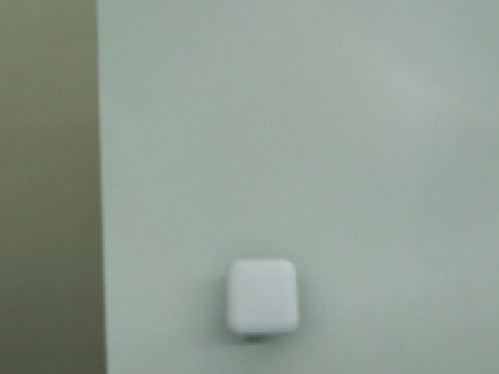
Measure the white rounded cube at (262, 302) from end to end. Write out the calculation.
Physical span ≈ 3.2 cm
Endpoints: (262, 259), (262, 335)
Apparent span = 335 - 259 = 76 px
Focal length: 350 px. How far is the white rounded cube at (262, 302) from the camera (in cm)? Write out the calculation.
Distance from the camera = focal length · physical span / apparent span = 350 · 3.2 / 76 = 14.7 cm
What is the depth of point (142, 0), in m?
0.248
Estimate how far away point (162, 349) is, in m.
0.179
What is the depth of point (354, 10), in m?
0.247
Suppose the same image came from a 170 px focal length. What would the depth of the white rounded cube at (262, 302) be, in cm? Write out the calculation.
Distance from the camera = focal length · physical span / apparent span = 170 · 3.2 / 76 = 7.2 cm
